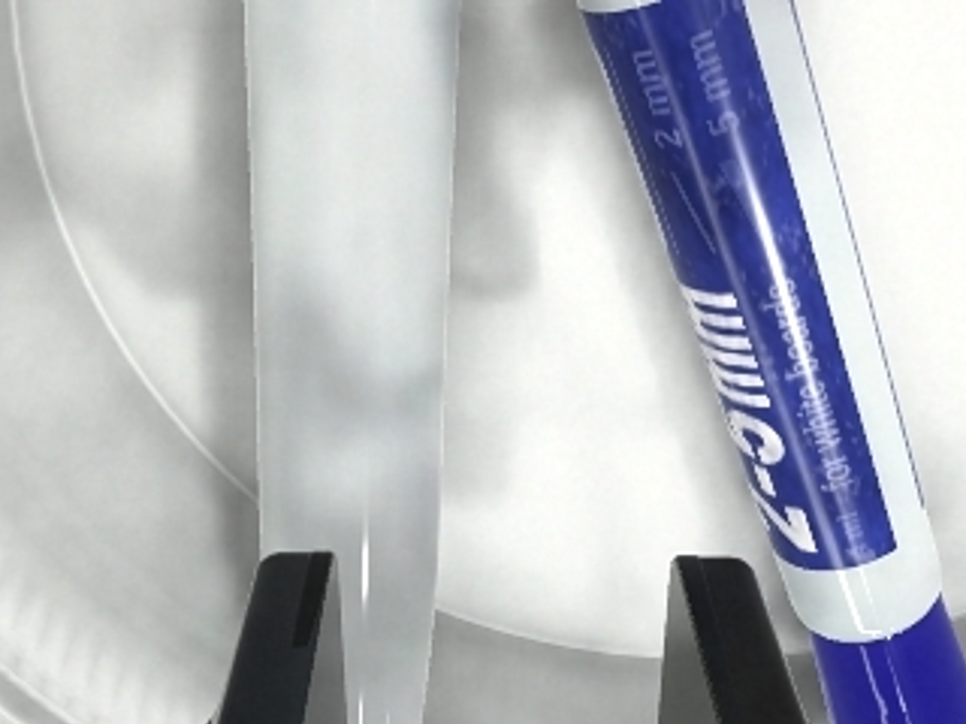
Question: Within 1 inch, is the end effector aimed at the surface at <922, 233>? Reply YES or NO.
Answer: NO

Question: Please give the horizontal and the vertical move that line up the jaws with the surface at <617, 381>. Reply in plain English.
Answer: The alignment correction needed for the surface at <617, 381> in the gripper's frame is 0.5 inches to the right and 0.3 inches up.

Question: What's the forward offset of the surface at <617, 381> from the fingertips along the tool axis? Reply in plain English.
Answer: The approach-axis offset between the TCP and the surface at <617, 381> is 1.8 inches.

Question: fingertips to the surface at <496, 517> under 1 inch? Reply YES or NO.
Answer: NO

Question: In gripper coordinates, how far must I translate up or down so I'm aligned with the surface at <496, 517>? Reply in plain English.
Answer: The gripper's vertical error to the surface at <496, 517>, expressed in its own frame, is 0.5 inches down.

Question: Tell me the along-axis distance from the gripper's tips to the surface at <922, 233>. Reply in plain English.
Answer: Looking down the gripper's axis, the fingertips are behind the surface at <922, 233> by 1.7 inches.

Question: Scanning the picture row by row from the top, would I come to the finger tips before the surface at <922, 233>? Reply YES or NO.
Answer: NO.

